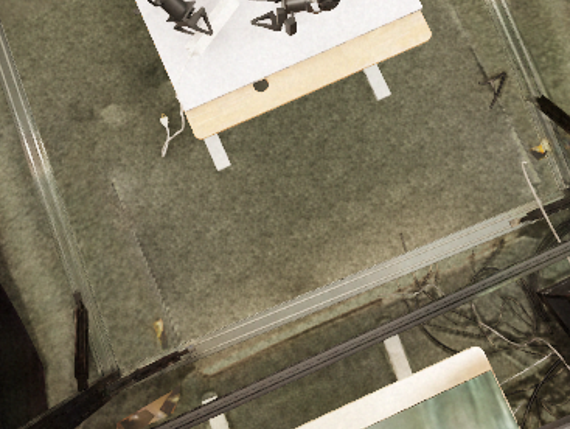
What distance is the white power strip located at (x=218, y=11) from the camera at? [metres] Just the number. 1.61
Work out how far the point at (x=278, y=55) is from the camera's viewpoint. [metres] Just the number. 1.74
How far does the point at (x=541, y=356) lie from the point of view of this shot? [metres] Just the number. 2.30
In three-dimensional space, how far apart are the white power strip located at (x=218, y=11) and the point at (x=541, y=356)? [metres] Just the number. 1.81
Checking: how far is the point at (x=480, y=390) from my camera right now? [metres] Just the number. 1.56
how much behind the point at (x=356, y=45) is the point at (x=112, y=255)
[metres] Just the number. 0.55
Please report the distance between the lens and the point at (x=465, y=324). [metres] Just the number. 2.31
